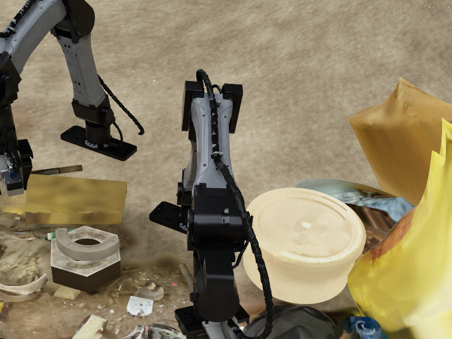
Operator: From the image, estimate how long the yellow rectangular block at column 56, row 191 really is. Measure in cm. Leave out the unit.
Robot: 21.4
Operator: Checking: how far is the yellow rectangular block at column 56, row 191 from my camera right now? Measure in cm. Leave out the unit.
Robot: 126.6
